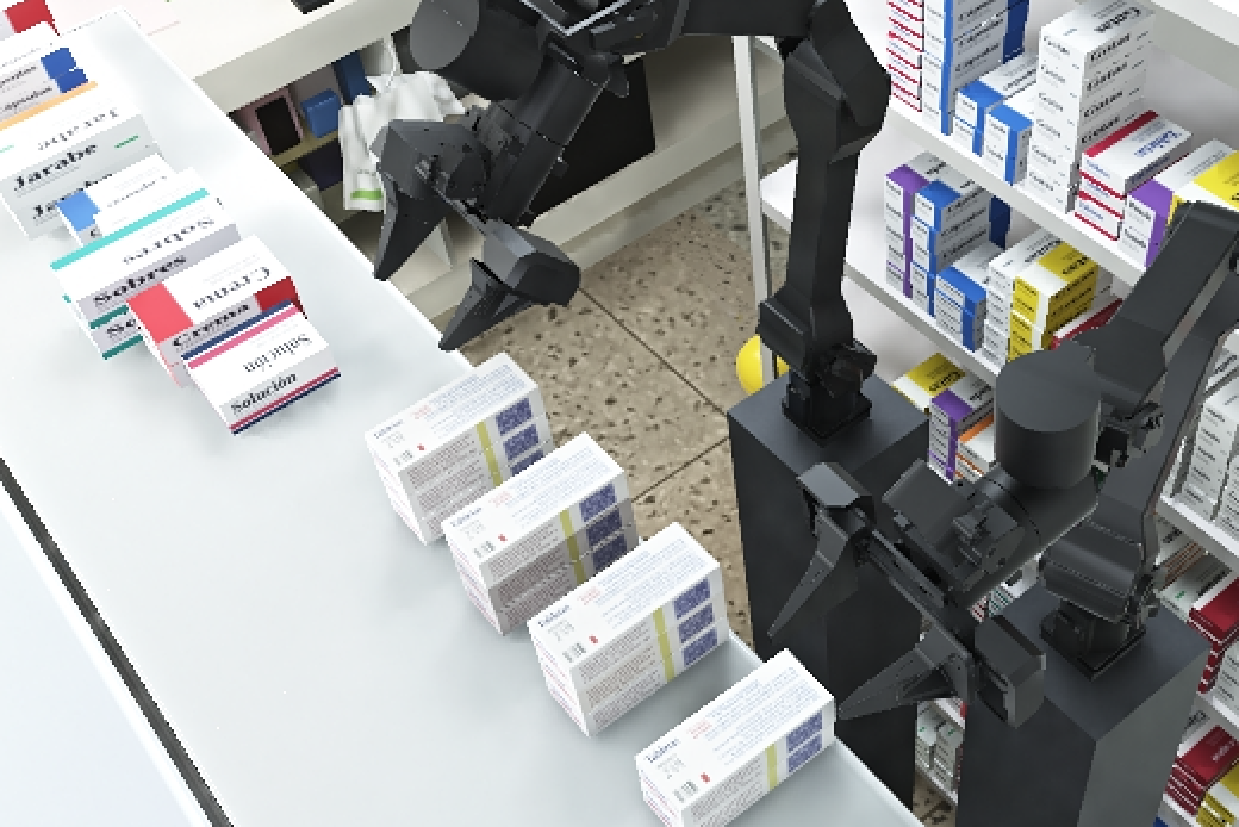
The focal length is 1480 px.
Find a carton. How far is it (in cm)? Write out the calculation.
Position in the image: (763, 716)
Edge pixels: (656, 798), (814, 679)
Size in the image = √((814 - 656)² + (798 - 679)²) = 198 px
Actual size ≈ 11.1 cm
Depth = focal length × actual size / size in the image = 1480 × 11.1 / 198 = 83.0 cm
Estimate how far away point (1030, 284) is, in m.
1.75
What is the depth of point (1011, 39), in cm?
169.9
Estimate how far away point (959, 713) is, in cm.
262.7
